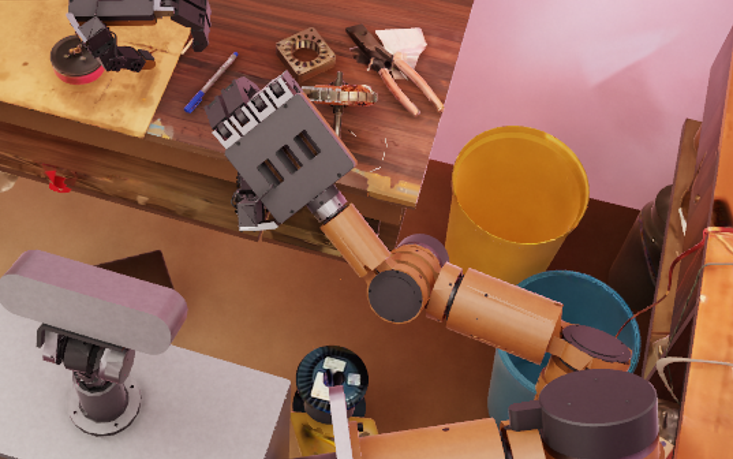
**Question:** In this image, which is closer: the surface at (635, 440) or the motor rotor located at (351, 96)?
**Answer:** surface at (635, 440)

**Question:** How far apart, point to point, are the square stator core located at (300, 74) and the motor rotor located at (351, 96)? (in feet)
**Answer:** 0.5

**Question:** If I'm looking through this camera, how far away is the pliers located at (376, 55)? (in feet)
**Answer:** 6.6

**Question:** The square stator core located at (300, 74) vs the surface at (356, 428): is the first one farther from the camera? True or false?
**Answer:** True

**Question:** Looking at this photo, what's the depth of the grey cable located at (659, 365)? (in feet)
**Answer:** 5.8

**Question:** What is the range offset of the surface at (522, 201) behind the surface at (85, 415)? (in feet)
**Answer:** 4.7

